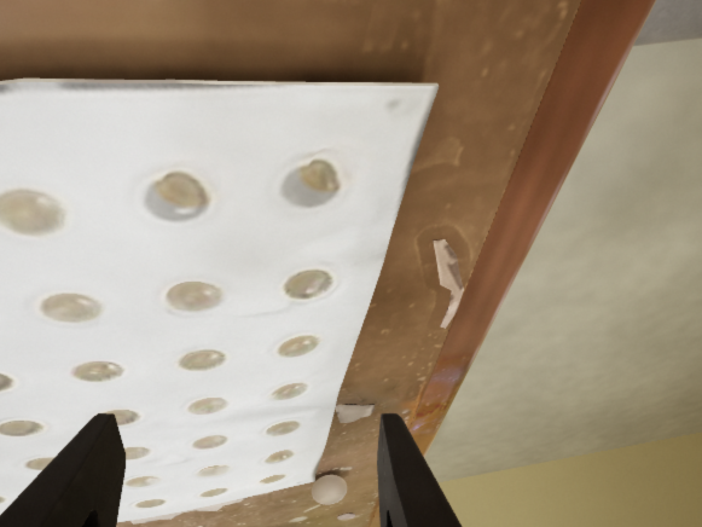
The gripper tips — how far from the white scrap at [451, 283] (meters)? Number only.
0.157
Would you say the surface at [96, 163] is less than 0.04 m from the gripper's fingertips? Answer yes or no.
No.
Is the closest approach of the TCP's axis to the surface at [435, 261] within 0.05 m? Answer yes or no.
No.
